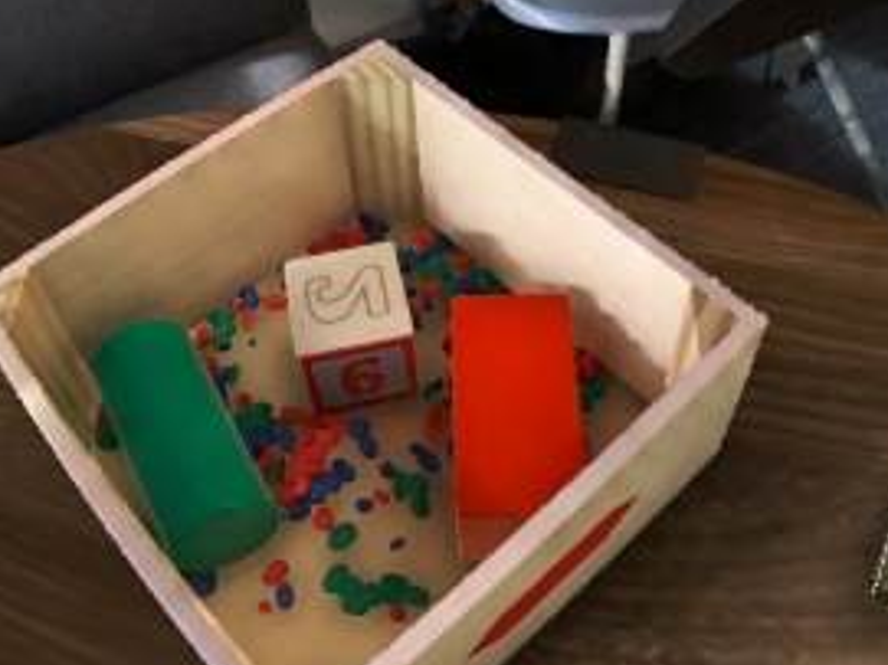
Q: Jaw opening for the block at (355, 296)?
A: 1.1 in
Q: Of the block at (355, 296) and the green block at (217, 522), which is a longer way from the camera?
A: the block
Q: From the camera, how far is the loose beads at (309, 463)?
A: 9.1 in
